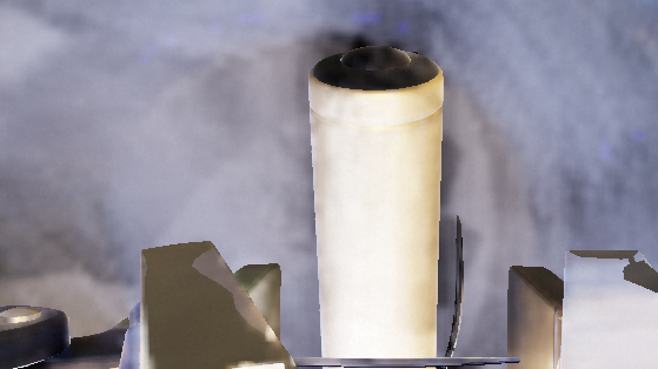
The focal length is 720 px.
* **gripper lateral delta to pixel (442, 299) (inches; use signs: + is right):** 0.4
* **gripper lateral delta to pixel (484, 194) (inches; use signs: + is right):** 0.8
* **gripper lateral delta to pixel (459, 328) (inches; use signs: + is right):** 0.6
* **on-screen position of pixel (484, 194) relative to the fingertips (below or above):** above
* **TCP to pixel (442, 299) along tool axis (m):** 0.017
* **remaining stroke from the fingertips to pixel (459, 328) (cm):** 2.0
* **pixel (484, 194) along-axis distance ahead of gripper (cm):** 0.7
